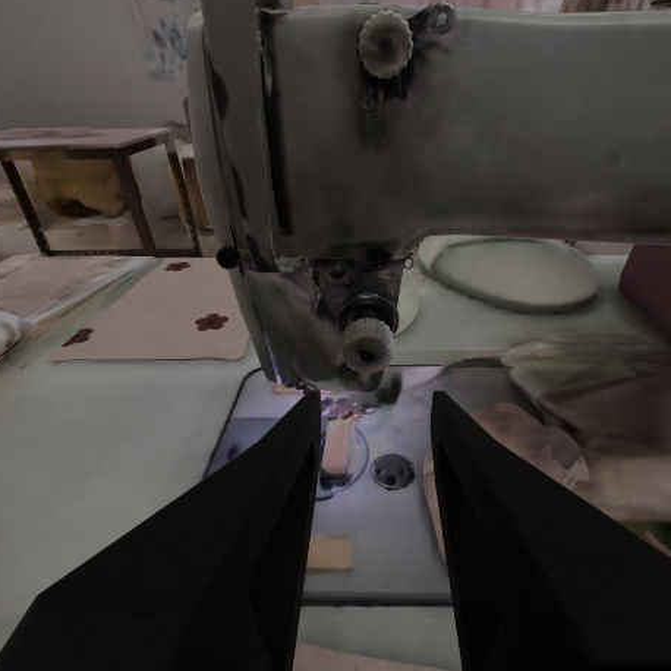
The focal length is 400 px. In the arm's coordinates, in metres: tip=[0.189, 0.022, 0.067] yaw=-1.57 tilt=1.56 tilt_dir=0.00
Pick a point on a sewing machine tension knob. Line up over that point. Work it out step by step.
Sewing machine tension knob: at (358, 346)
Spot straight below the gripper: (375, 598)
Gap right in the image ≈ -0.006 m
Gap up in the image ≈ 0.024 m
Image right, in the arm's axes = (cos(yaw), sin(yaw)) = (cos(-1.57), sin(-1.57)) = (0.001, -1.000)
Image up, in the arm's axes = (-sin(yaw), cos(yaw)) = (1.000, 0.001)
Move = gap right × image right + gap up × image up = -0.006 × (0.001, -1.000) + 0.024 × (1.000, 0.001) = (0.024, 0.006) m
Goal = tip + move = (0.189, 0.022) + (0.024, 0.006) = (0.213, 0.028) m
Distance to move = √(0.024² + 0.006²) = 0.025 m
Lined up before the move (within 0.02 m)? 0.025 ≥ 0.02, so no
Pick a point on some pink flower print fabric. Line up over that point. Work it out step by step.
Pink flower print fabric: at (158, 312)
Spot straight below the gripper: (375, 598)
Gap right in the image ≈ -0.219 m
Gap up in the image ≈ 0.264 m
Image right, in the arm's axes = (cos(yaw), sin(yaw)) = (cos(-1.57), sin(-1.57)) = (0.001, -1.000)
Image up, in the arm's axes = (-sin(yaw), cos(yaw)) = (1.000, 0.001)
Move = gap right × image right + gap up × image up = -0.219 × (0.001, -1.000) + 0.264 × (1.000, 0.001) = (0.264, 0.219) m
Goal = tip + move = (0.189, 0.022) + (0.264, 0.219) = (0.453, 0.241) m
Distance to move = √(0.264² + 0.219²) = 0.343 m
Lined up before the move (within 0.02 m)? 0.343 ≥ 0.02, so no
